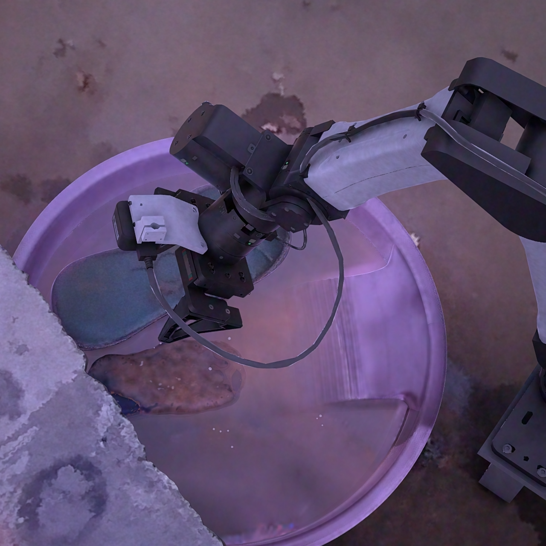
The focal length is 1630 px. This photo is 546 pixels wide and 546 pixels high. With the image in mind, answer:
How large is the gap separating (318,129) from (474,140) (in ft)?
0.75

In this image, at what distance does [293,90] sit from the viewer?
6.624 ft

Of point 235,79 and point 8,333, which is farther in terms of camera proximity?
point 235,79

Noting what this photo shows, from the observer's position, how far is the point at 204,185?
179.1 cm

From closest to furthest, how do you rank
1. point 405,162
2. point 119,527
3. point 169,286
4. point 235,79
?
point 405,162 → point 119,527 → point 169,286 → point 235,79

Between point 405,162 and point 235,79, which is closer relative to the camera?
point 405,162

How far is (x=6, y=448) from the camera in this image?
150.1 centimetres

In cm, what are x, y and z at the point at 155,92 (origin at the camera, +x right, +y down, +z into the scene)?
(-14.4, -22.2, 200.2)

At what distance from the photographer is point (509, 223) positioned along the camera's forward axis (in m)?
1.25

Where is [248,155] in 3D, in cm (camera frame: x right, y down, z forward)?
(-2.2, -10.3, 143.2)

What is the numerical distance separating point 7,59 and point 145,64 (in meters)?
0.17

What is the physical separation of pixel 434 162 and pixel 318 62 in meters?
0.84

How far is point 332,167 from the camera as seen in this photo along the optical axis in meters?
1.35

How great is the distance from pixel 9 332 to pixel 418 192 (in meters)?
0.63

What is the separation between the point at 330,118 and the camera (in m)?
2.01

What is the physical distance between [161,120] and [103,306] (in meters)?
0.35

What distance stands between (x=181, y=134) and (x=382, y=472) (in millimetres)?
445

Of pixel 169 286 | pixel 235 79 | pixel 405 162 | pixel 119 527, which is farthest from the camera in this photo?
pixel 235 79

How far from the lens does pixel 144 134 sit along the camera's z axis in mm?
1980

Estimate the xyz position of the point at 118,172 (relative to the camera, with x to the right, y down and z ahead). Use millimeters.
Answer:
(-169, -110, 1779)

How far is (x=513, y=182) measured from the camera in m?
1.20

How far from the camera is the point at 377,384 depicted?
1.75m

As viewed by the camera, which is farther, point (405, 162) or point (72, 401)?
point (72, 401)
